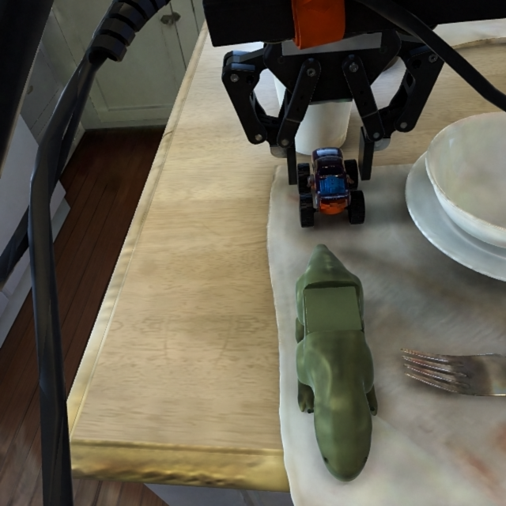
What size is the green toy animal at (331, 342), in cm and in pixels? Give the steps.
Actual span ≈ 15.0 cm
Edges: (321, 243), (345, 481)
Span in the image = √((345 − 321)² + (481 − 243)²) = 239 px
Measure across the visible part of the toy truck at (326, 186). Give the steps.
Actual span ≈ 5.1 cm
Edges: (298, 188), (358, 184)
Span in the image = √((358 − 298)² + (188 − 184)²) = 60 px
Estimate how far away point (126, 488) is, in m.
1.11
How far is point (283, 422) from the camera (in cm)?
26.9
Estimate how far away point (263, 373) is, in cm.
29.5
